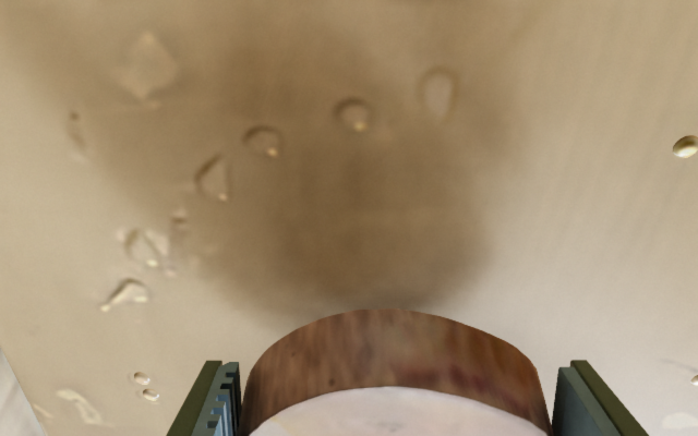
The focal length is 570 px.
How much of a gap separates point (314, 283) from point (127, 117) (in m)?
0.059

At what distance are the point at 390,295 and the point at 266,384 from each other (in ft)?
0.142

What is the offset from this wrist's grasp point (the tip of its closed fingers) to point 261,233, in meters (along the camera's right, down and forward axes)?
(-0.031, -0.039, 0.007)

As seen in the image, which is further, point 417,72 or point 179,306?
point 179,306

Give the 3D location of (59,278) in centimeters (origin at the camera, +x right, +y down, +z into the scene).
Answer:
(-7.3, 1.5, 14.3)

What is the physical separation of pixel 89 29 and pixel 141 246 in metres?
0.052

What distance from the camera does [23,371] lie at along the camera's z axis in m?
0.165

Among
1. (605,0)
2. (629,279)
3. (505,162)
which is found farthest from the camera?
(629,279)

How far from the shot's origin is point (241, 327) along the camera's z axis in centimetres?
15.4

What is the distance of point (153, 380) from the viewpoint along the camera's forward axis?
0.168 meters

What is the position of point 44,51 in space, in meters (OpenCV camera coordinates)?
(-0.058, -0.032, 0.107)

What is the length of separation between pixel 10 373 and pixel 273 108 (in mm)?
122

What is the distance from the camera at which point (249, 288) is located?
14.5 centimetres

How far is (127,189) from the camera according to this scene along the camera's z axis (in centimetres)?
12.6

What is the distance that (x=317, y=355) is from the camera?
112mm

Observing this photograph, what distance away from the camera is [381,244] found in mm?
136

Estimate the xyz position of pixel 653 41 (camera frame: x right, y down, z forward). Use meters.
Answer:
(0.057, -0.033, 0.106)

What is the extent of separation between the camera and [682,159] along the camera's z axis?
0.122 m

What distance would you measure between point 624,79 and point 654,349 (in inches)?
3.40

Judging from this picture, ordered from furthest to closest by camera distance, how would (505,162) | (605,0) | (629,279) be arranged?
(629,279) > (505,162) > (605,0)

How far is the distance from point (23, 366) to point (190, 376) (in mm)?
48

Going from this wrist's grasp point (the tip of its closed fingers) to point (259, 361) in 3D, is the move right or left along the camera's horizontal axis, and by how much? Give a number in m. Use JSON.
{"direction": "left", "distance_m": 0.030}

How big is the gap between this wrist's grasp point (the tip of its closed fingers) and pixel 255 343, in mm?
48

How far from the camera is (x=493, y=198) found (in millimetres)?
128

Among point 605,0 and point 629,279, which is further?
point 629,279

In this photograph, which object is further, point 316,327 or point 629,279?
point 629,279

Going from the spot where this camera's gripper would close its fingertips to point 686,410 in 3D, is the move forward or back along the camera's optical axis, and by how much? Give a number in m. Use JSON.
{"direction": "forward", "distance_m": 0.050}
